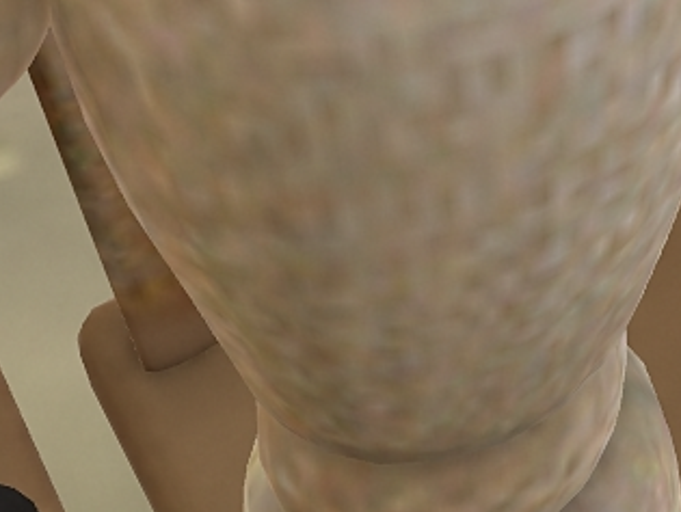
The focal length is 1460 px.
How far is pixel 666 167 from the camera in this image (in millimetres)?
76

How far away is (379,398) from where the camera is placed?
84mm

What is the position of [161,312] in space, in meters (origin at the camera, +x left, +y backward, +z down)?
(0.094, -0.797, 0.031)

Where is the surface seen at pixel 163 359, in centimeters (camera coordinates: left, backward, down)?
(9.6, -81.6, 5.7)

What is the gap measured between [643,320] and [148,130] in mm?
762

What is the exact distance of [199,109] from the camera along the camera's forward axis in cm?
6.9

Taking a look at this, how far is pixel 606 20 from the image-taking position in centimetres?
6.5

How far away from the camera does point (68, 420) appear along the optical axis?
139.5cm

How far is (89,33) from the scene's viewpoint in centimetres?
7.1

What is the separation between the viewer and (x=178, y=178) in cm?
7.3

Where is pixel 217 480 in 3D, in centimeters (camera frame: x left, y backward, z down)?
(6.3, -76.1, 11.6)

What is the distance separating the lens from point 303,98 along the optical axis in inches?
2.58

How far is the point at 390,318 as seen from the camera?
0.250ft
